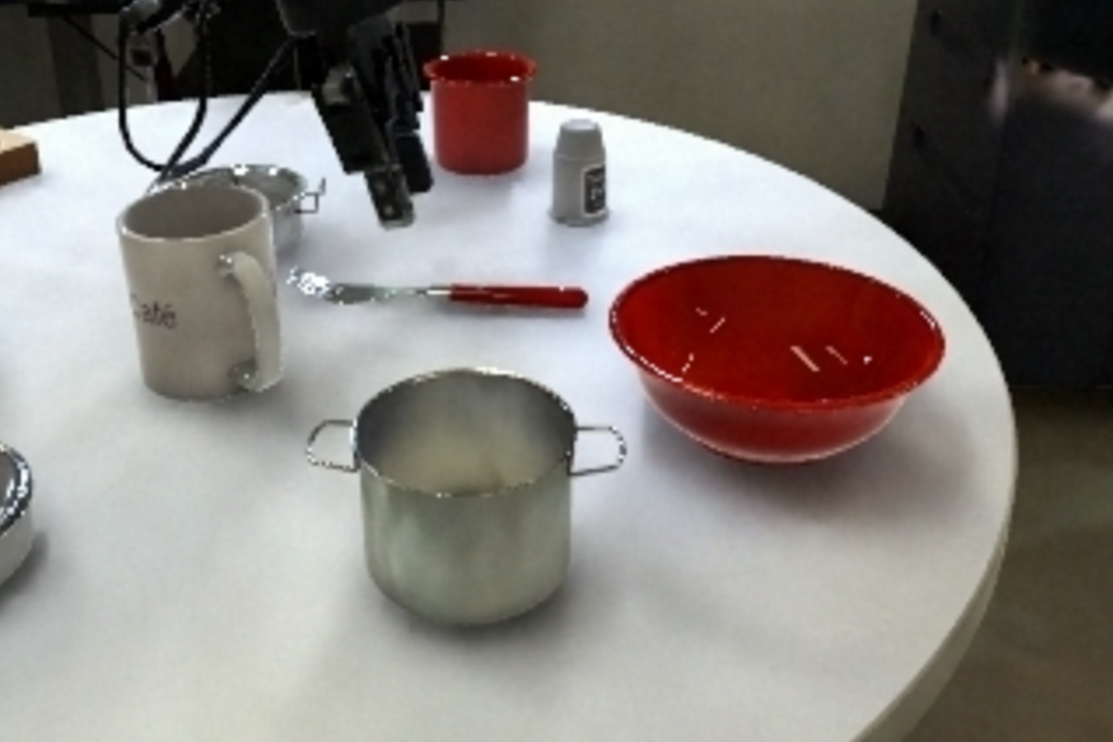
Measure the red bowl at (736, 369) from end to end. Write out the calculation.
Real span: about 14.5 cm
Opposite edges: (630, 360), (940, 360)
Span in pixels = 940 - 630 = 310 px
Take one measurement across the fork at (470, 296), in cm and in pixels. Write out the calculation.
Real span: about 18.9 cm
Opposite edges: (287, 283), (584, 305)
Span in pixels = sqrt((584 - 287)^2 + (305 - 283)^2) = 298 px
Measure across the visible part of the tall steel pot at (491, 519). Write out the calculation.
Real span: about 11.0 cm
Opposite edges: (425, 374), (544, 598)
Span in pixels = sqrt((544 - 425)^2 + (598 - 374)^2) = 254 px
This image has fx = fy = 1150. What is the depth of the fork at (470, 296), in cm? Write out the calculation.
Distance = focal length * real span / span in pixels = 1150 * 18.9 / 298 = 72.9 cm
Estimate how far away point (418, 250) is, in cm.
80.9
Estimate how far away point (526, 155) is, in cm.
95.0
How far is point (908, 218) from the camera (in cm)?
217.4
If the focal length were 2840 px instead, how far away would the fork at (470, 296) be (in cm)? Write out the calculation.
Distance = focal length * real span / span in pixels = 2840 * 18.9 / 298 = 180.1 cm
